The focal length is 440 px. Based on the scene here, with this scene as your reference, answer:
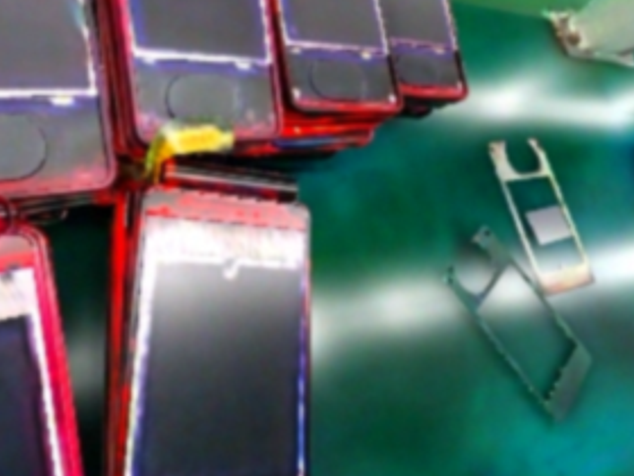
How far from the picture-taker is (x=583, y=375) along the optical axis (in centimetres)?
28.8

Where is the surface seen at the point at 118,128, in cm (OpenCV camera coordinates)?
(-6.7, -3.7, 13.5)

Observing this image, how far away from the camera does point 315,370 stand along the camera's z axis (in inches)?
8.07

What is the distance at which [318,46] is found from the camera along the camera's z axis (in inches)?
6.54

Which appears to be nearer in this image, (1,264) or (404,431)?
(1,264)

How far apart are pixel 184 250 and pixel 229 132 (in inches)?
1.39

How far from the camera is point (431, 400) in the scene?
0.234 meters

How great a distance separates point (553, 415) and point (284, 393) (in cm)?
19.4

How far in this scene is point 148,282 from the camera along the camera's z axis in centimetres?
11.1

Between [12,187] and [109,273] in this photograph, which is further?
[109,273]

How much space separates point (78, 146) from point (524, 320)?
25.5cm

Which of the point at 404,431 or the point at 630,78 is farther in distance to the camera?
the point at 630,78

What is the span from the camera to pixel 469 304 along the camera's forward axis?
10.13 inches

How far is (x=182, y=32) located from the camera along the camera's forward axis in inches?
4.75

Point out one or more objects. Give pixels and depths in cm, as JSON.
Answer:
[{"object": "phone", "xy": [200, 465], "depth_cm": 11.4}]

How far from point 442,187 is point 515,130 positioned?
8.6cm

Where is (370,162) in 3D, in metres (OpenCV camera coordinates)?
(0.026, -0.043, 0.250)

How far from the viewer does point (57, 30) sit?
0.326 feet
